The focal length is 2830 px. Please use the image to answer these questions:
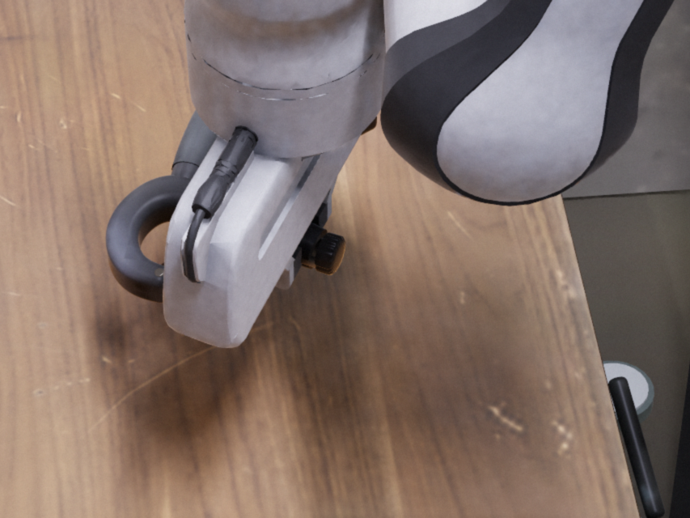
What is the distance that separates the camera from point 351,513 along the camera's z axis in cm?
131.5

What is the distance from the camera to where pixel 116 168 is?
1.482m

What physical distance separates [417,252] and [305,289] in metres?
0.063

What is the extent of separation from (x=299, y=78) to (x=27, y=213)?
0.314 meters

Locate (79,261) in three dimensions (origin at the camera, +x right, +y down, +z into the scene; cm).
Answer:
(-13.4, 0.1, 143.2)

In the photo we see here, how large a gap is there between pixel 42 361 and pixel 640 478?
68.6 cm

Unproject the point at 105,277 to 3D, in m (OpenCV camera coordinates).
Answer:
(-0.121, 0.009, 1.425)

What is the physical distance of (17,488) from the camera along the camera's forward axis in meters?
1.324

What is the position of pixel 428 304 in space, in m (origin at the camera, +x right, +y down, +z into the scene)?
(0.042, 0.023, 1.412)

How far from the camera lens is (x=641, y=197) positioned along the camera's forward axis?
108.02 inches

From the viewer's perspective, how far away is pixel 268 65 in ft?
3.873

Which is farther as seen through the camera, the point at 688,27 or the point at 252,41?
the point at 688,27

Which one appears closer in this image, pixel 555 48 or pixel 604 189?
pixel 555 48

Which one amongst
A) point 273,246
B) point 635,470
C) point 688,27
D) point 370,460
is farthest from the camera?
point 688,27

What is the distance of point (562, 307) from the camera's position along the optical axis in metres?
1.411

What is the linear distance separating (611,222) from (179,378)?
1.388 m

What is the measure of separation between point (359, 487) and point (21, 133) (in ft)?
1.000

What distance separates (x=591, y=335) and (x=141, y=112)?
0.283m

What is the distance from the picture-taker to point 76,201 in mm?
1464

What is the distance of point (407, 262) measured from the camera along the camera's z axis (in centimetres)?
143.4

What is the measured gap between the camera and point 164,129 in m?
1.504

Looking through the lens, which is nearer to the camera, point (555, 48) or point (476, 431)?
point (555, 48)

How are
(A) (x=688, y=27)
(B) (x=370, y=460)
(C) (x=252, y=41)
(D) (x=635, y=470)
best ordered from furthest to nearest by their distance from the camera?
(A) (x=688, y=27) > (D) (x=635, y=470) > (B) (x=370, y=460) > (C) (x=252, y=41)
